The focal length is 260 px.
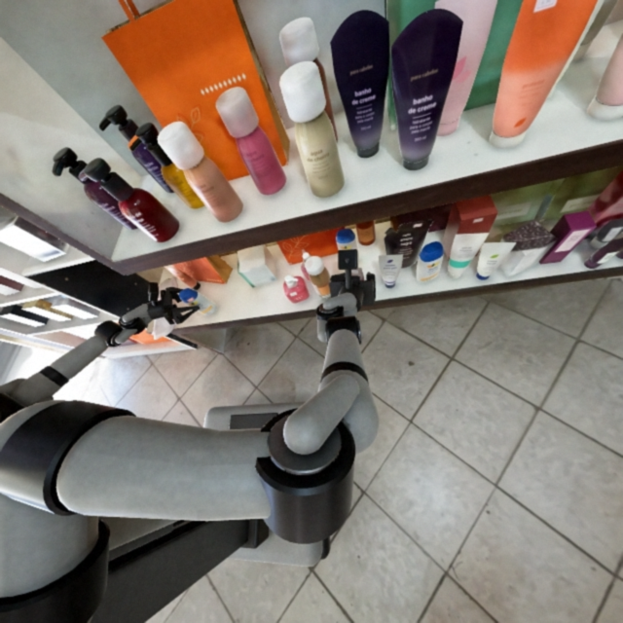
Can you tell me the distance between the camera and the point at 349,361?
34.3 centimetres

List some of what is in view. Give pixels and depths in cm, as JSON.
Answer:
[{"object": "large orange tube", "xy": [528, 57], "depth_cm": 31.2}, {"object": "peach bottle", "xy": [168, 138], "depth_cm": 37.7}, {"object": "dark pump bottle", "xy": [118, 116], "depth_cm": 48.0}, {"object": "dark purple tube", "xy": [427, 82], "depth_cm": 33.2}]

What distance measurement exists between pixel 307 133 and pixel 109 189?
0.356m

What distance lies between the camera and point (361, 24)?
1.105 feet

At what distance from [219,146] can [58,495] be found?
577 mm

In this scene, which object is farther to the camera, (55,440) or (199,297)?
(199,297)

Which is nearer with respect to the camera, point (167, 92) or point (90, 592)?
point (90, 592)

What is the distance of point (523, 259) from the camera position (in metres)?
0.610

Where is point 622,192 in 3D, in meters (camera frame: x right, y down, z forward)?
(0.657, -0.252, 0.539)

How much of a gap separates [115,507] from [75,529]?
107 millimetres

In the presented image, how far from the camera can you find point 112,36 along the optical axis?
1.285 feet

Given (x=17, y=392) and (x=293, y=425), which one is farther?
(x=17, y=392)

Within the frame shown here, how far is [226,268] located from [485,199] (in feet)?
2.673

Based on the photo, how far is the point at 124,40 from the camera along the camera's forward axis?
0.395 metres

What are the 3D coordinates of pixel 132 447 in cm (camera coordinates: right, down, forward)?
(-14.8, 11.2, 21.1)

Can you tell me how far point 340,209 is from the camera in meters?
0.458

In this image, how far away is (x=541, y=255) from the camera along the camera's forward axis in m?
0.634

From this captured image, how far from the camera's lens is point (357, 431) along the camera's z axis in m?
0.250
